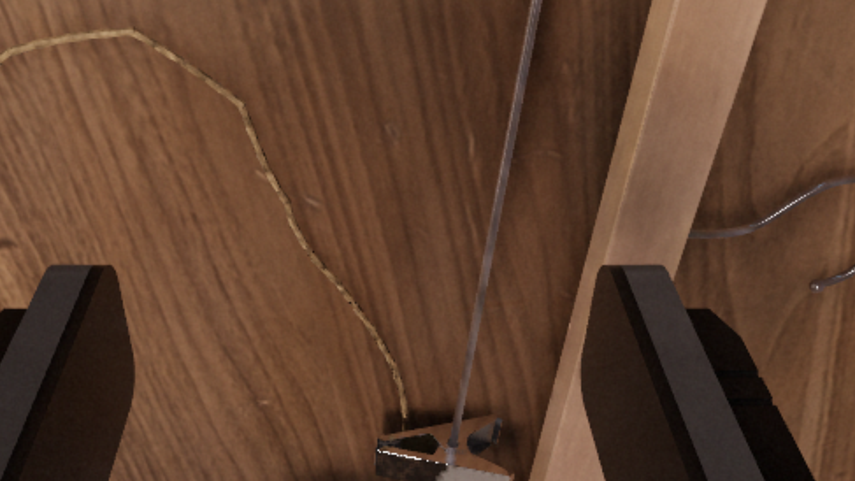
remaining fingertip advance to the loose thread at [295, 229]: 0.151 meters
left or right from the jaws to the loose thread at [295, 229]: left
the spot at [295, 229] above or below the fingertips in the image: above
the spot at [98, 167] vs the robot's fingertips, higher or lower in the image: higher
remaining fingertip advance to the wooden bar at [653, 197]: 0.136 meters
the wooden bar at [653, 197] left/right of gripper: right
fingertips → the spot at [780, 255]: 0.232 meters
